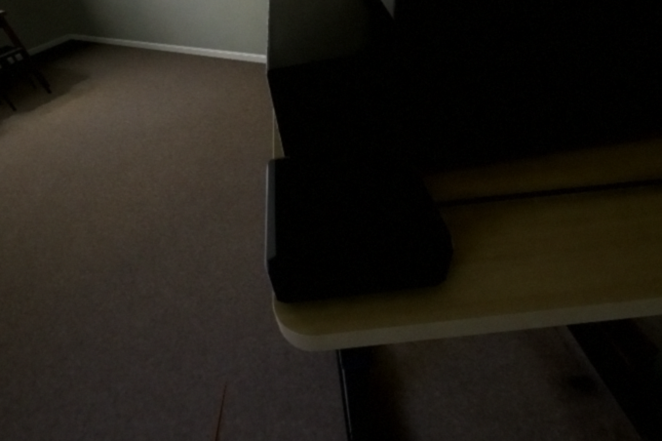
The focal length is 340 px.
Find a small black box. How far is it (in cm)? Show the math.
Pixel: (327, 225)
Opposite edges: (265, 231), (438, 210)
Size in pixels = √((438 − 265)² + (231 − 210)²) = 174 px
Physical size ≈ 10.6 cm
Depth = focal length × physical size ÷ size in pixels = 340 × 10.6 ÷ 174 = 20.7 cm
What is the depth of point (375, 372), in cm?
114.5
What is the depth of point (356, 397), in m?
0.729
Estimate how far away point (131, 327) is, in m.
1.415
